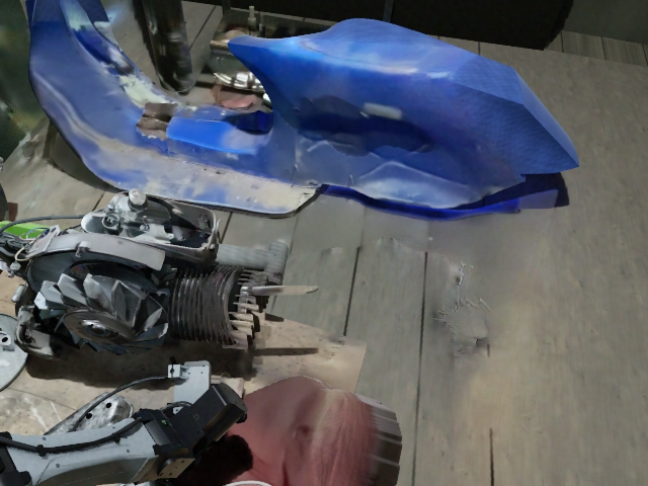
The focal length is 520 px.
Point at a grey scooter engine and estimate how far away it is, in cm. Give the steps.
Position in the image: (104, 295)
Opposite edges: (22, 279), (285, 262)
Size in the image = √((285 − 22)² + (279 − 262)²) = 264 px
True size ≈ 42.7 cm
Depth = focal length × true size / size in the image = 520 × 42.7 / 264 = 84.1 cm
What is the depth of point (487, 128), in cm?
141.9
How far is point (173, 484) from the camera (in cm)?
84.6
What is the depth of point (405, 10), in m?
2.233
